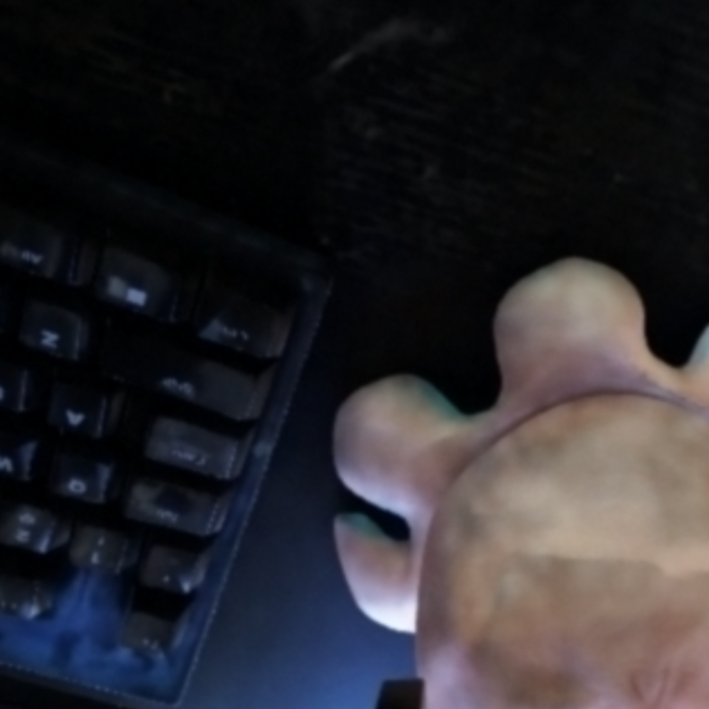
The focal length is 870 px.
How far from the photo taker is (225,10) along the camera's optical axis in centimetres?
22.5

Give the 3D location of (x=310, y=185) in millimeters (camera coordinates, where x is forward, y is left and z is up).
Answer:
(240, 9, 42)

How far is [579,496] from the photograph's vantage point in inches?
7.19

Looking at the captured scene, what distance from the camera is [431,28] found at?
0.719 ft

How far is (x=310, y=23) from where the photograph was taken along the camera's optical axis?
223 mm

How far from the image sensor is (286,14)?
0.223m

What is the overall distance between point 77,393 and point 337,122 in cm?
9.4

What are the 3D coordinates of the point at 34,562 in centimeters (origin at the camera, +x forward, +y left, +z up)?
(26.0, 8.7, -6.0)

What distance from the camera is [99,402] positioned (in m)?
0.235

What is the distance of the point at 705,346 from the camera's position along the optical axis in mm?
229

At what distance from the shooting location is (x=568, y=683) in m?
0.172

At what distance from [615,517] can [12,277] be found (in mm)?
153

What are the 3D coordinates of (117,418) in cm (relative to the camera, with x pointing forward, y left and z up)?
(24.5, 6.0, -1.9)

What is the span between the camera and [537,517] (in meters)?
0.182
